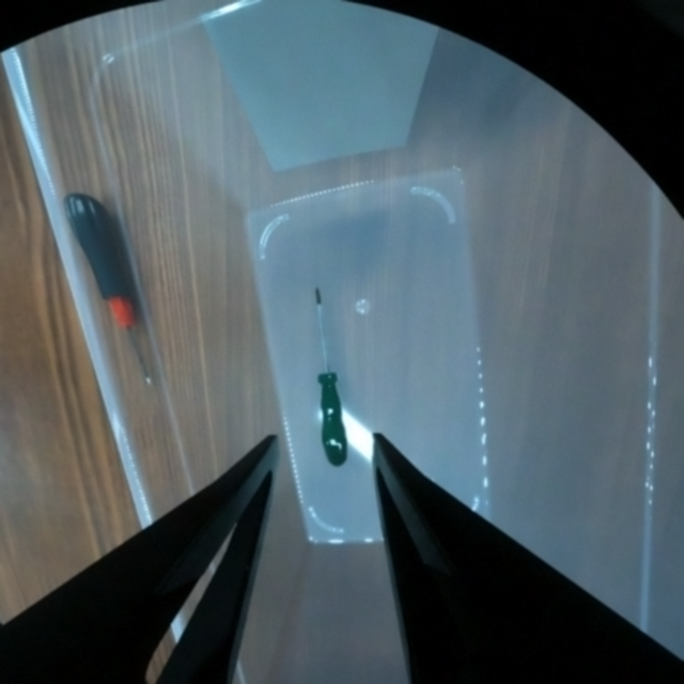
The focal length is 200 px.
**Question:** How much should the claw move across and up or down to aim at the point at <127, 495> (centimeters)? Digits only. Use signs: + is left and up.
**Answer:** 19.6, -12.6

**Question:** From the TCP, which is closer: the point at <0, 405> or the green-handled screwdriver?
**Answer:** green-handled screwdriver

**Question:** How deep is the point at <66, 414> relative to the fingertips, in the gripper's pointing direction (centimeters)? Digits only.
**Answer:** 9.8

**Question:** What's the forward offset of the point at <127, 495> from the fingertips along the tool axis (centimeters)? Digits only.
**Answer:** 7.8

**Question:** What lateral offset separates the point at <66, 414> from the gripper's fingertips (centimeters)? Digits only. Positive means left.
**Answer:** 24.5

